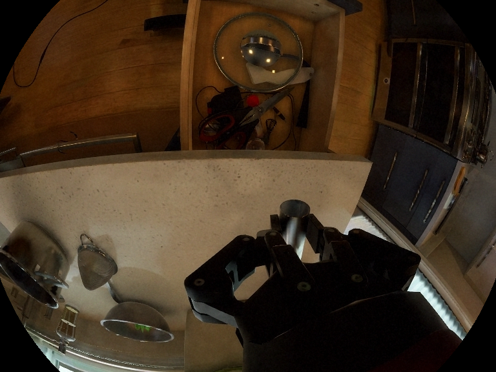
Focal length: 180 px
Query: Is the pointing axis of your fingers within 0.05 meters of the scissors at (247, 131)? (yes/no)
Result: no
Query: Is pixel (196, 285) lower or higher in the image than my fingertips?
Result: lower
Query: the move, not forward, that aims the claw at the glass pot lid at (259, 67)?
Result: 0.026 meters to the left, 0.213 meters up
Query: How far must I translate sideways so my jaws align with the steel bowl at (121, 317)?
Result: 0.320 meters to the left
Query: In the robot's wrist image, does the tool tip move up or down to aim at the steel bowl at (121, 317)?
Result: down
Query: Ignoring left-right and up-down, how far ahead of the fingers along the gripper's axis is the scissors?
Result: 0.201 meters
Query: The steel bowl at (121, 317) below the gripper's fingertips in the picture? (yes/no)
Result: yes
